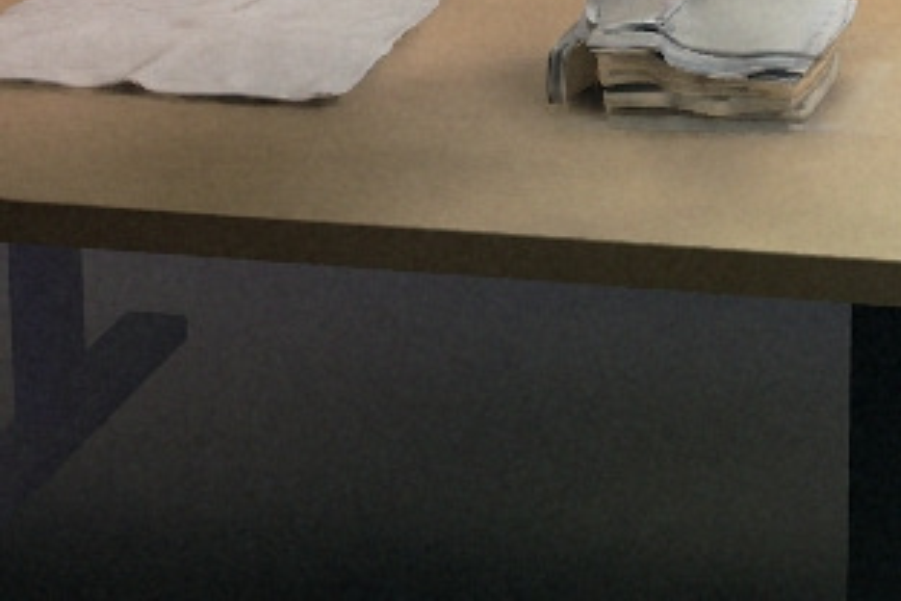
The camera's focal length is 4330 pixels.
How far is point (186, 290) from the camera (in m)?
4.873
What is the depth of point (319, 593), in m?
4.050
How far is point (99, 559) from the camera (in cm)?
412.7
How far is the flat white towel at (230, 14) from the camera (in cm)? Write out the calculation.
True size ~ 30.8 cm
Edges: (15, 4), (418, 24)
Size in pixels = sqrt((418 - 15)**2 + (24 - 4)**2) = 403 px
Distance = focal length * true size / size in pixels = 4330 * 30.8 / 403 = 330.9 cm
